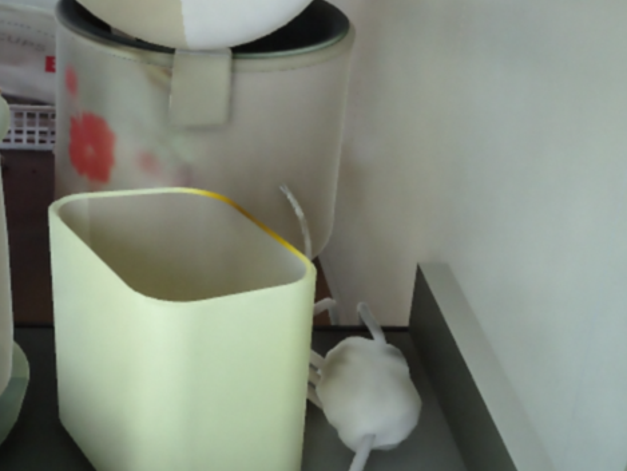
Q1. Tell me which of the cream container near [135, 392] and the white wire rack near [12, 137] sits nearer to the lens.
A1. the cream container

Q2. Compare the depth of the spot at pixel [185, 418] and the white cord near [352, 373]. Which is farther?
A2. the white cord near [352, 373]

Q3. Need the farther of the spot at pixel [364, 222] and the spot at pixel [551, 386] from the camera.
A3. the spot at pixel [364, 222]

